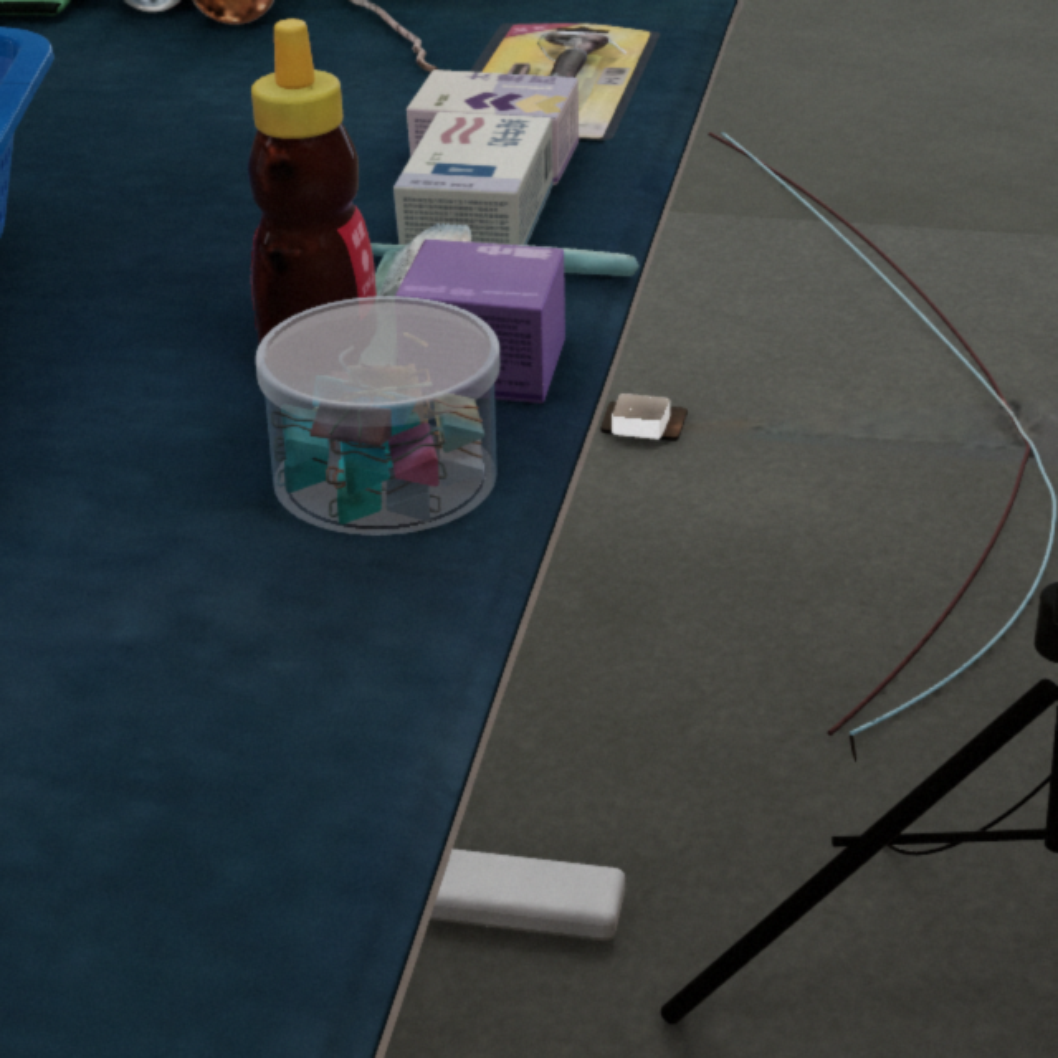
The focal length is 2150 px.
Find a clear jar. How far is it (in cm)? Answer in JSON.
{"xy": [448, 465], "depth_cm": 88.5}
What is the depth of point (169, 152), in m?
1.252
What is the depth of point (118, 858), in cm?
72.3
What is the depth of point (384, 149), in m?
1.251
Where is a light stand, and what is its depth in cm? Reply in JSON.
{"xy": [829, 881], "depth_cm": 161.9}
